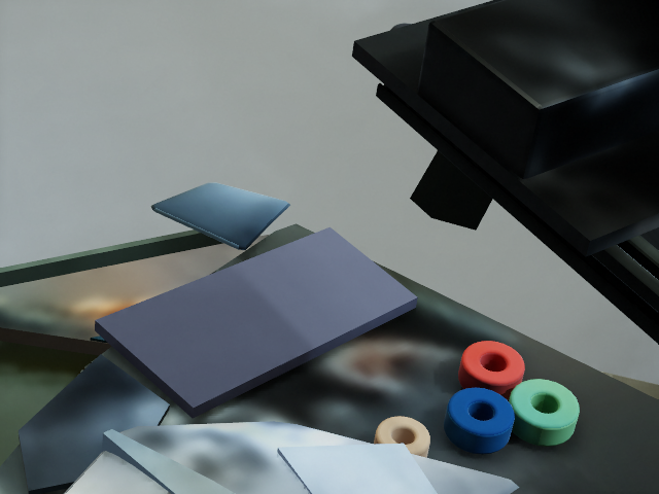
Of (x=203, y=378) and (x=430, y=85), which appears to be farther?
(x=203, y=378)

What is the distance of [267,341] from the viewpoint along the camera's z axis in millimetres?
941

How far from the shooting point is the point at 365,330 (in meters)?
0.97

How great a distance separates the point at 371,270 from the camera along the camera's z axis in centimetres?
99.8

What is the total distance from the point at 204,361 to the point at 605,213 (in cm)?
31.7

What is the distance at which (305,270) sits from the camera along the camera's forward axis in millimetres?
992

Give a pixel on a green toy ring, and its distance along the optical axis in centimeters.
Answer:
(524, 399), 91.7 centimeters

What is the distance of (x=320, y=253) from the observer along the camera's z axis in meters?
1.00

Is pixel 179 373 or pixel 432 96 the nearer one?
pixel 432 96

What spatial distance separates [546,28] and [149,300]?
0.34 metres

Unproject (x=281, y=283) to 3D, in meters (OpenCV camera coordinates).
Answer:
(-0.027, 0.021, 0.980)

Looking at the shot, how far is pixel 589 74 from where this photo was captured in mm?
682

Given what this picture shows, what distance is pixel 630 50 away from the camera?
2.296 feet

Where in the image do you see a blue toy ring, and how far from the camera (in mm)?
[483, 422], 900 mm

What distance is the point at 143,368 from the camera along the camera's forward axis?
91.9 cm

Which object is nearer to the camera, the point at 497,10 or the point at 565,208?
the point at 565,208

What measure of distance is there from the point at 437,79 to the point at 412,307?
0.30 meters

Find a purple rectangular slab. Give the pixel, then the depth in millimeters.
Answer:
(236, 329), 946 millimeters

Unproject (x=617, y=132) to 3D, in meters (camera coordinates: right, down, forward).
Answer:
(0.117, -0.047, 0.701)
